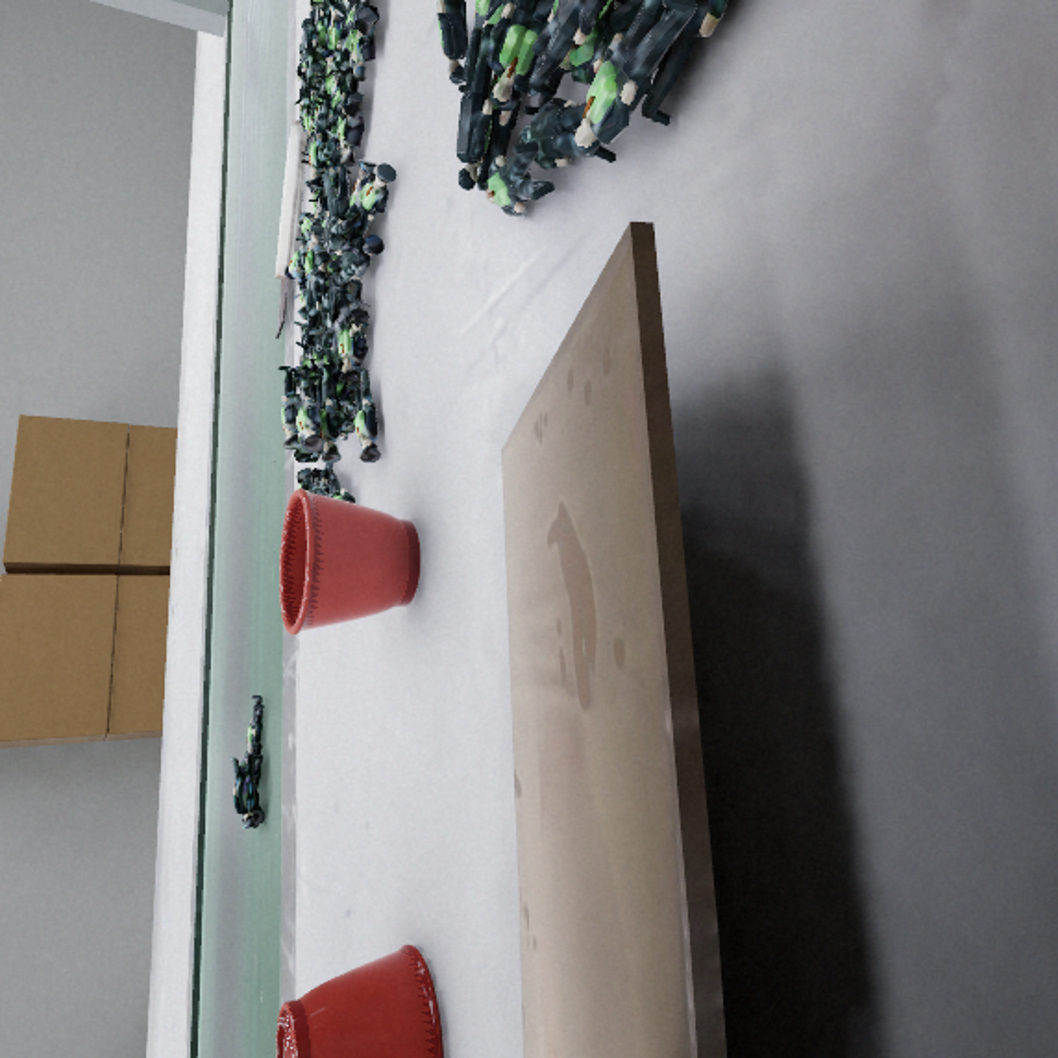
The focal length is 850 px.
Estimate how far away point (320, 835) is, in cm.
31.2
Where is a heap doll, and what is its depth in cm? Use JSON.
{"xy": [631, 78], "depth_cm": 13.0}
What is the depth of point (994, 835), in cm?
8.1
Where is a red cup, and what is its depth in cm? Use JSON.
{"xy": [376, 552], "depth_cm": 22.2}
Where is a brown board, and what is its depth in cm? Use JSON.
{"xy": [627, 962], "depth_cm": 9.0}
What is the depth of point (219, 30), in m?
0.927
